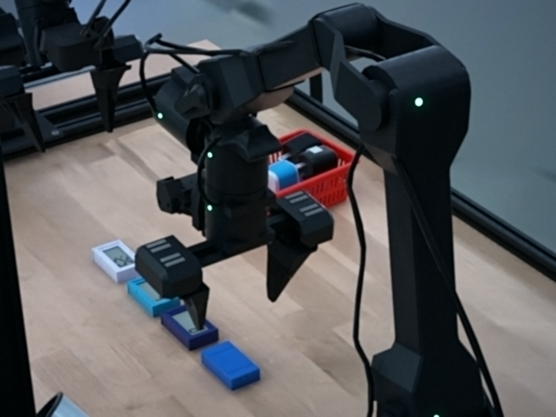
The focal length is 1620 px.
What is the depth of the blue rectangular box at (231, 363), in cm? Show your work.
Actual size ≈ 3.7 cm
Endpoints: (218, 378), (242, 352)
Size in pixels = √((242 - 218)² + (378 - 352)²) = 35 px
Depth = focal length · actual size / size in pixels = 1620 · 3.7 / 35 = 171.3 cm
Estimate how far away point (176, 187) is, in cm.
149.7
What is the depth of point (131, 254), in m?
1.78
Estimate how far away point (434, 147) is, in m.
1.19
